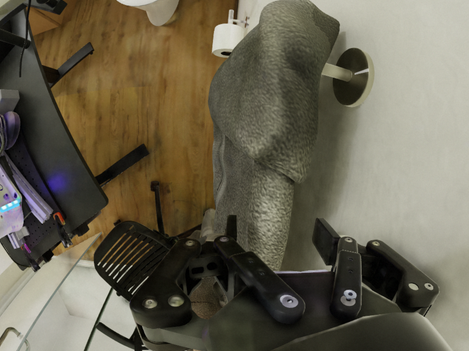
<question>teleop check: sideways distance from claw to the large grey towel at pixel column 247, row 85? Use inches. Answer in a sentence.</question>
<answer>The lateral offset of the large grey towel at pixel column 247, row 85 from the gripper fingertips is 1 inch left.</answer>
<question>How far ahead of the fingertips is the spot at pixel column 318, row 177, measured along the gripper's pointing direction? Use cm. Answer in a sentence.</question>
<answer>Along the tool axis, the spot at pixel column 318, row 177 sits beyond the tool tip by 7 centimeters.</answer>
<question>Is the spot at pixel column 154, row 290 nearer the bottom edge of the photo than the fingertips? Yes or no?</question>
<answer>Yes.</answer>
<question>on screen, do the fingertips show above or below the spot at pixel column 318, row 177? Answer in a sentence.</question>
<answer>The fingertips appear below the spot at pixel column 318, row 177 in the picture.</answer>
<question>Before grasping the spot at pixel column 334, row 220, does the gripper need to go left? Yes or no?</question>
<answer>No</answer>
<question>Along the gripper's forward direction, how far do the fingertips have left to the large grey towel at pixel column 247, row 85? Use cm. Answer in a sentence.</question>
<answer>Looking down the gripper's axis, the fingertips are behind the large grey towel at pixel column 247, row 85 by 1 centimeter.</answer>
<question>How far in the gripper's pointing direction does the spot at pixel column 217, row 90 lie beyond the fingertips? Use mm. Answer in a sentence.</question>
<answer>Depth-wise, along the approach, the spot at pixel column 217, row 90 lies in front of the fingers by 105 millimeters.</answer>
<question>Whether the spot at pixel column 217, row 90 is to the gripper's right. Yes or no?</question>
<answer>No</answer>
